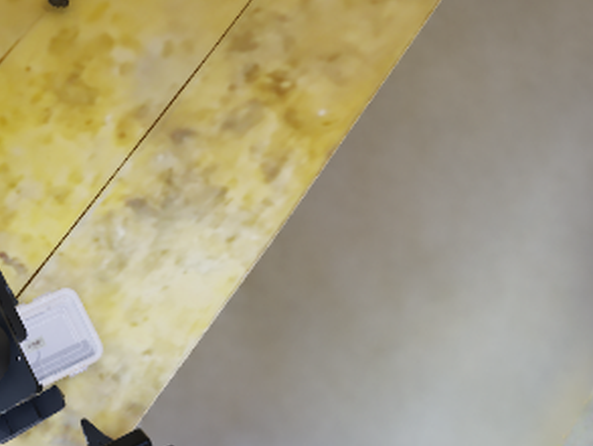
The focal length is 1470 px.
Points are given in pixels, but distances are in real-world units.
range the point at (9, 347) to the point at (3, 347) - 10 mm
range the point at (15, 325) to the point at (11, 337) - 16 mm
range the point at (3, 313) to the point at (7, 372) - 47 mm
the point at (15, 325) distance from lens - 1180 mm
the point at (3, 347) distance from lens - 1154 mm
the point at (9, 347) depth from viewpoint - 1164 mm
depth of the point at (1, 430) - 1182 mm
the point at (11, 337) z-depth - 1167 mm
